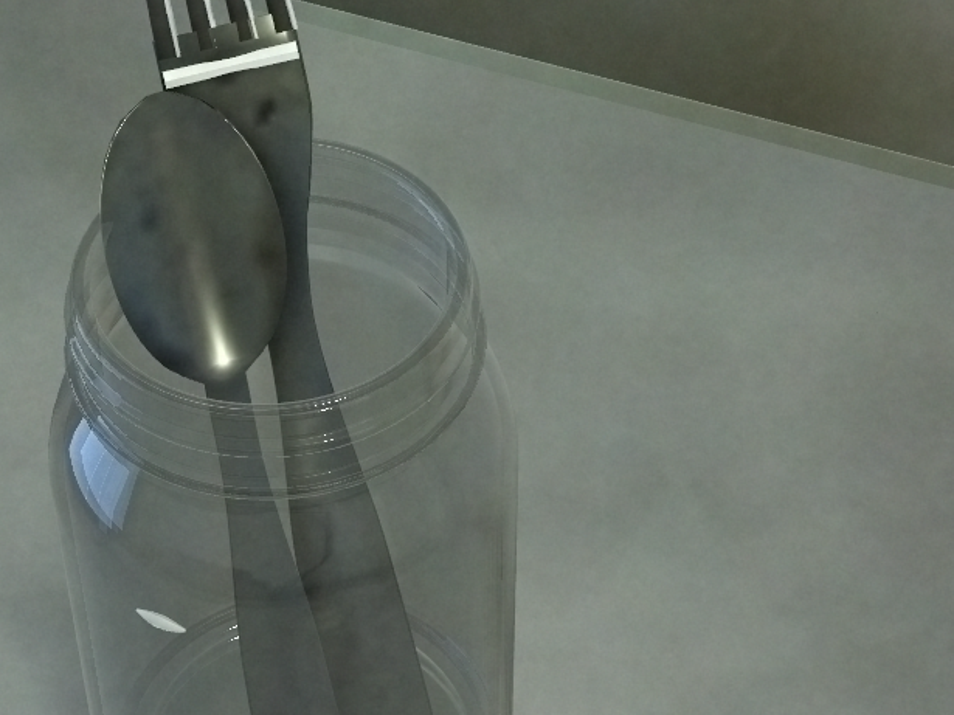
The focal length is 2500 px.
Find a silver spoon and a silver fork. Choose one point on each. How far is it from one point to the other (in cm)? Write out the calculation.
Silver spoon: at (197, 188), depth ≈ 41.5 cm
Silver fork: at (270, 106), depth ≈ 41.3 cm
Offset in the image plane ≈ 1.8 cm
Depth offset = 41.5 − 41.3 = 0.2 cm
Distance = √(offset in the image plane² + depth offset²) = √(1.8² + 0.2²) = 1.8 cm
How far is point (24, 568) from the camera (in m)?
0.531
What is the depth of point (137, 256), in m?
0.412
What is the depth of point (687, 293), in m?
0.585
